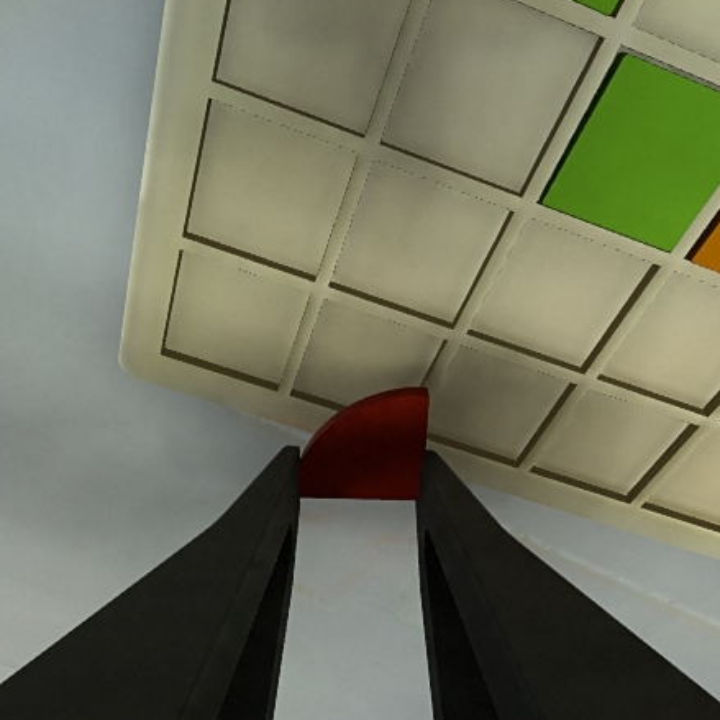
[INFO] the surface at column 209, row 555 distance from viewpoint: 3 in
[INFO] distance from camera to the surface at column 363, row 120: 4 in
[INFO] nearer to lens (the surface at column 227, row 369 / the surface at column 158, row 130): the surface at column 158, row 130
[INFO] the surface at column 499, row 392 range from camera: 5 in
[INFO] camera range to the surface at column 596, row 182: 4 in
[INFO] the surface at column 287, row 517 z distance from camera: 4 in
[INFO] the surface at column 287, row 517 to the surface at column 158, row 130 dist: 3 in
